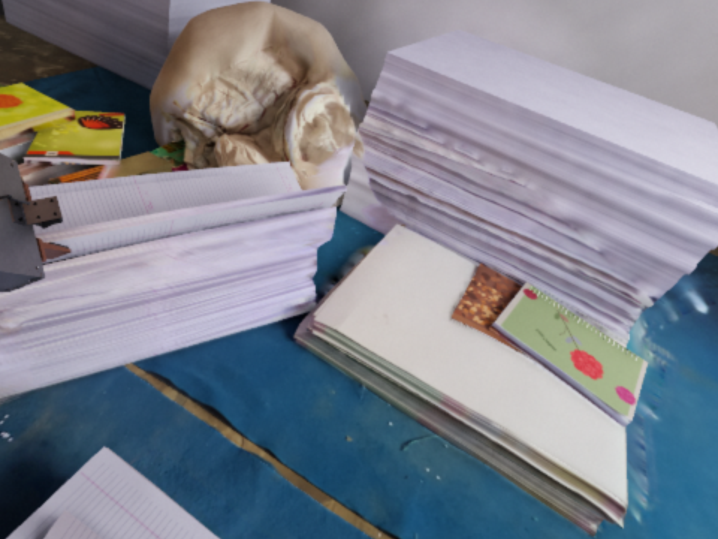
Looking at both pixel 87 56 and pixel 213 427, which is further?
pixel 87 56

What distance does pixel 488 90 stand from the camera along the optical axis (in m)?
0.969

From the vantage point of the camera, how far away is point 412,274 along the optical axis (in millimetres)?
1050

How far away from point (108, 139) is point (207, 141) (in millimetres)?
270

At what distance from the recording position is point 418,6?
5.667ft

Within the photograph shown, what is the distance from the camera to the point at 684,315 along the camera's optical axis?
1374mm

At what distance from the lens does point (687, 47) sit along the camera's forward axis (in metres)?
1.507

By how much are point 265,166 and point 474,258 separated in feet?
1.933

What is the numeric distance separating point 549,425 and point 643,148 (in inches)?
22.85

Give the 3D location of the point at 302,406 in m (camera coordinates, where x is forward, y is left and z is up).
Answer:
(0.805, 0.103, -0.241)

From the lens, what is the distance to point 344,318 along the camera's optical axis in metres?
0.894

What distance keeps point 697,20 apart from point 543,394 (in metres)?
1.398

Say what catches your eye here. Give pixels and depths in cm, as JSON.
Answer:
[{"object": "green spiral notebook", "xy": [543, 322], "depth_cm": 102.3}, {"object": "green school notebook", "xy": [54, 141], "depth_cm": 87.2}]

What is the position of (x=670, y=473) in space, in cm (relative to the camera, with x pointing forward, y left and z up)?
(93.8, -59.6, -38.9)

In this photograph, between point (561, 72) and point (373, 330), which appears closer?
point (373, 330)

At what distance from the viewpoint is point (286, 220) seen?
0.778 m

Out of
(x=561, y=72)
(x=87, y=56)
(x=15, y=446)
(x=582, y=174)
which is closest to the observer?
(x=15, y=446)

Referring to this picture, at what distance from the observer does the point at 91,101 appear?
136.8 centimetres
